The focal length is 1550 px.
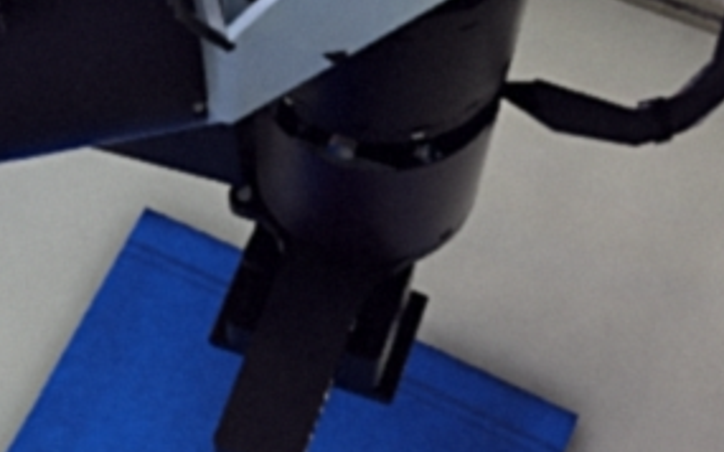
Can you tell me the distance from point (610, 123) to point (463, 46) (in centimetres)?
5.7

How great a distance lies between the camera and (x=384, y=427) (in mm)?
501

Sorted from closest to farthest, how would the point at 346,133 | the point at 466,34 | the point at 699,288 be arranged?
the point at 466,34
the point at 346,133
the point at 699,288

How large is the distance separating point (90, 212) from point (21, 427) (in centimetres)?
8.2

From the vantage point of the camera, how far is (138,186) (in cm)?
54.1

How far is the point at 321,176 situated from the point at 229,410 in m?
0.059

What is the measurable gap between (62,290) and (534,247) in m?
0.163

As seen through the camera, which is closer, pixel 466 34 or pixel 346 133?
pixel 466 34

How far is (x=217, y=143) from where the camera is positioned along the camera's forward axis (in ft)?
1.175

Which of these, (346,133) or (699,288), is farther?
(699,288)

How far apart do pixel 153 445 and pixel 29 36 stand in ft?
0.807

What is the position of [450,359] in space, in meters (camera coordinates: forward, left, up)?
(0.512, -0.029, -0.044)

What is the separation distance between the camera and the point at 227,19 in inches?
11.28

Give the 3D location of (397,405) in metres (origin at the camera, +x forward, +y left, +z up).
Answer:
(0.504, -0.012, -0.058)

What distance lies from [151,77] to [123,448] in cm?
23.7

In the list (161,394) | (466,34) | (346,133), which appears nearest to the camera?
(466,34)

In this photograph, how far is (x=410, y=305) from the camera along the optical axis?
0.398m

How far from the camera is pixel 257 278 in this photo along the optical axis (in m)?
0.386

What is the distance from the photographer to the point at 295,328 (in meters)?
0.365

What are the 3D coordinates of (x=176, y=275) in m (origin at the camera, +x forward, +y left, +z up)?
(0.518, 0.062, -0.017)

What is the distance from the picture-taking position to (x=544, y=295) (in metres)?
0.533

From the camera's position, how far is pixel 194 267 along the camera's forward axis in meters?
0.520
